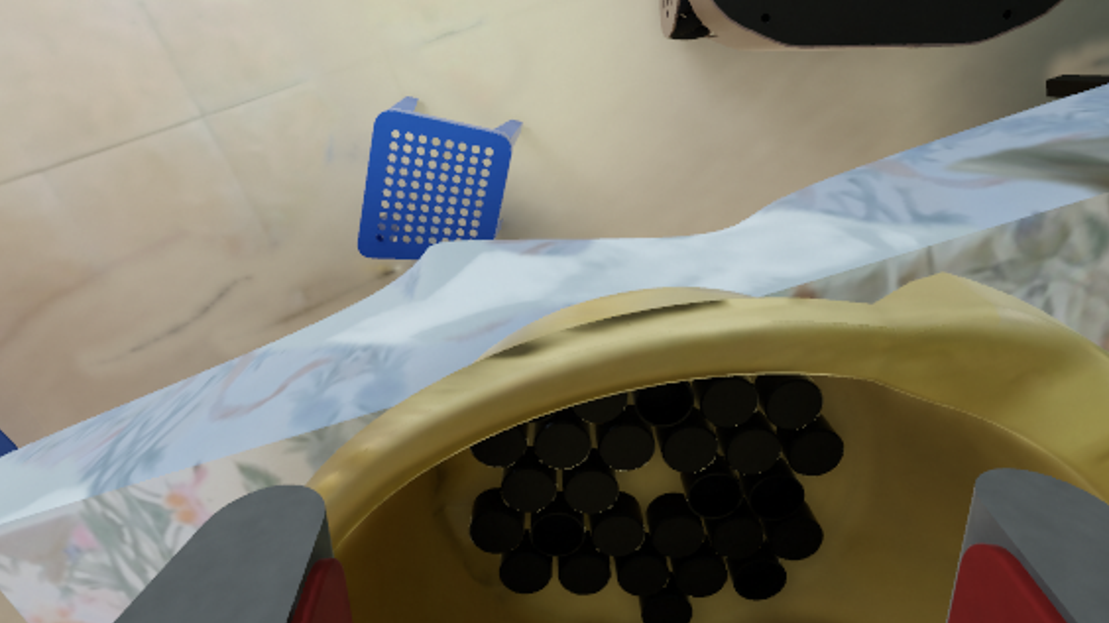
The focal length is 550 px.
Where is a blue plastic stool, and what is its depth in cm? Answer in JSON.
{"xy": [374, 240], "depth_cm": 82.8}
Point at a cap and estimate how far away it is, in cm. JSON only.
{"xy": [626, 449], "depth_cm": 33.6}
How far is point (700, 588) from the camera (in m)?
0.37
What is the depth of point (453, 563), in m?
0.37
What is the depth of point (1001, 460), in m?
0.24
